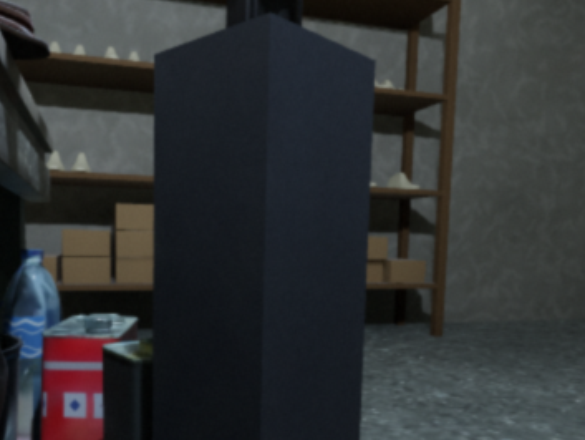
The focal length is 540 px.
whats closer to the camera the spot at pixel column 290, row 347 or the spot at pixel column 5, row 150
[A] the spot at pixel column 5, row 150
[B] the spot at pixel column 290, row 347
[B]
Compare the spot at pixel column 287, row 229 with the spot at pixel column 154, row 351: which one is closer to the camera?
[A] the spot at pixel column 154, row 351
[B] the spot at pixel column 287, row 229
[B]
Can you tell if the spot at pixel column 502, row 427 is more than 0.7 m away from the camera?
[A] Yes
[B] No
[A]
Tell me the distance from the camera to the spot at pixel column 259, row 29.
[A] 0.191 m
[B] 0.414 m
[C] 1.941 m
[D] 0.896 m
[B]
How far does the camera sit from the spot at pixel column 246, row 120?
[A] 0.419 m
[B] 0.603 m
[A]
Can you estimate how far the spot at pixel column 259, row 29 is from the spot at pixel column 287, row 229?
[A] 0.076 m
[B] 0.285 m
[C] 0.147 m
[D] 0.039 m
[C]
